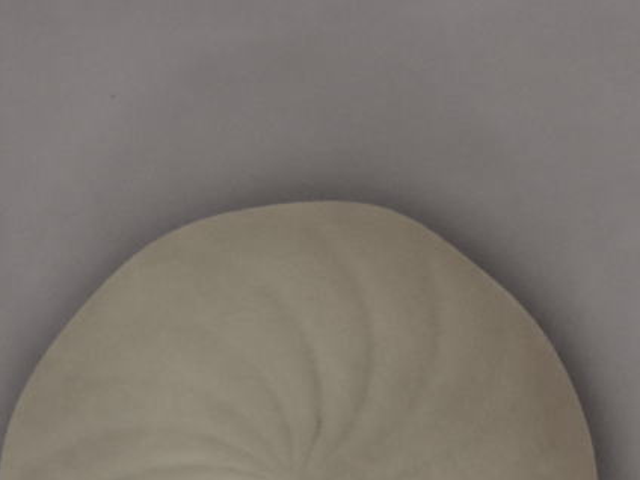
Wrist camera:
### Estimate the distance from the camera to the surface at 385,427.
179 millimeters

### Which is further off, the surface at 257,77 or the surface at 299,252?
the surface at 257,77

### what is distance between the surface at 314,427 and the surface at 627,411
66 millimeters

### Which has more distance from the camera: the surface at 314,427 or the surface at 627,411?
the surface at 627,411

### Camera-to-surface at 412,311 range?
189 millimeters

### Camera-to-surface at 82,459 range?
187 millimeters

